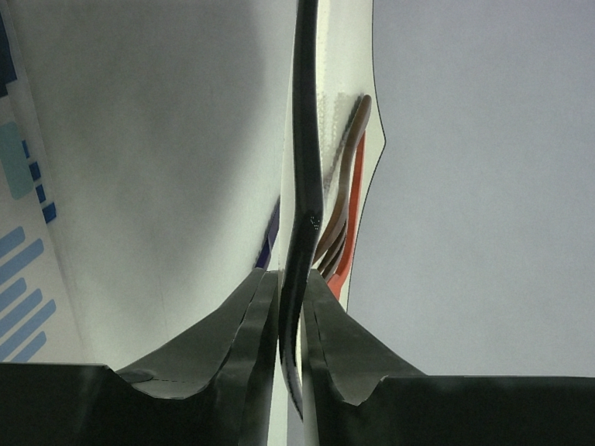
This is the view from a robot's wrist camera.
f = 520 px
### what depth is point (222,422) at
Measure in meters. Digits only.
0.069

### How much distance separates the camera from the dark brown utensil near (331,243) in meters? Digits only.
0.187

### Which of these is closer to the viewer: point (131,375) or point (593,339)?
point (131,375)

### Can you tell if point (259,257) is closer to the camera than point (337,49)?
No

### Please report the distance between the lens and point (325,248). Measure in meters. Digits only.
0.182

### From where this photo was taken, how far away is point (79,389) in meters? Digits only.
0.033

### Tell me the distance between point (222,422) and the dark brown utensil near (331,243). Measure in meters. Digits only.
0.122

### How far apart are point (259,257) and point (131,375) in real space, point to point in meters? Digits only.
0.365

